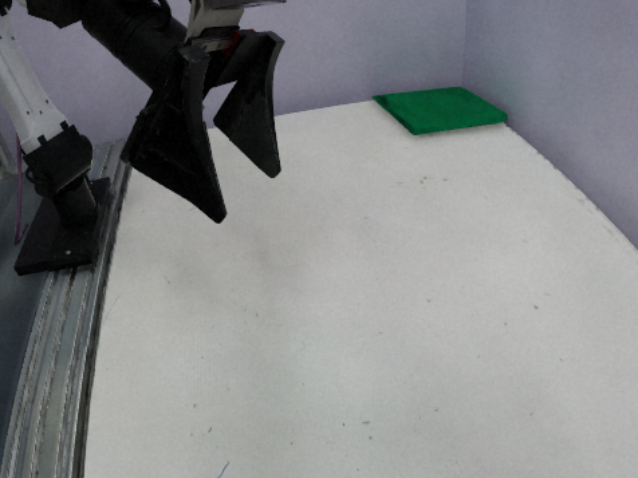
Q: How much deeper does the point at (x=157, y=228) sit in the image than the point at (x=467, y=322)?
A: Approx. 14.9 centimeters
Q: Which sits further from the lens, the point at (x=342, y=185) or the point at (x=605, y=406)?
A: The point at (x=342, y=185)
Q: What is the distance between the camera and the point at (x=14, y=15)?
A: Approx. 58.7 centimeters
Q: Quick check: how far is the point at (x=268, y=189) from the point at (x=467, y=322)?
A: Approx. 35.0 centimeters
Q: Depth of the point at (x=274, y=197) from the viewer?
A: Approx. 62.4 centimeters
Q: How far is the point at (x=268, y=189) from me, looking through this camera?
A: Approx. 64.1 centimeters
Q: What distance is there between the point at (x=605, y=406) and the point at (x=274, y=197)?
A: Approx. 50.5 centimeters
